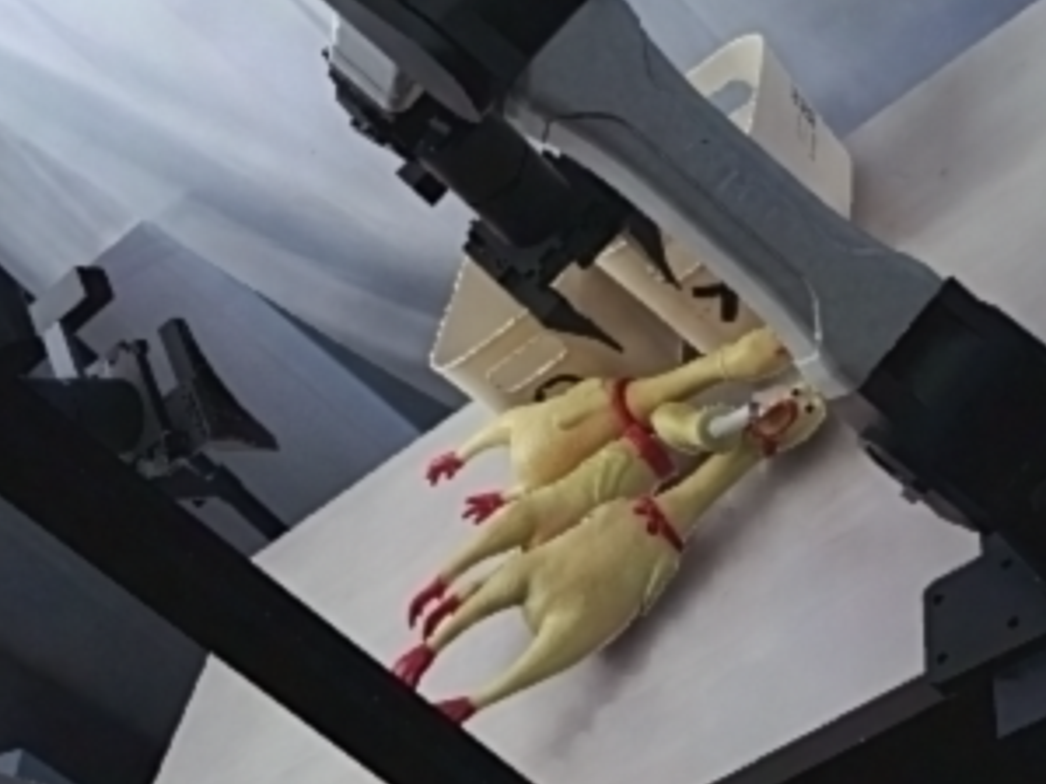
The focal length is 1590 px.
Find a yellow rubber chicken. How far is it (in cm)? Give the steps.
Pixel: (617, 537)
Edges: (593, 511), (654, 601)
Apparent size = sqrt((654 - 593)^2 + (601 - 511)^2) = 109 px
Physical size ≈ 7.7 cm
Depth = focal length * physical size / apparent size = 1590 * 7.7 / 109 = 112.3 cm
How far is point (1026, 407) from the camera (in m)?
0.718
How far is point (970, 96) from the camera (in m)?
1.326
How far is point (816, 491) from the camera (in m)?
1.072
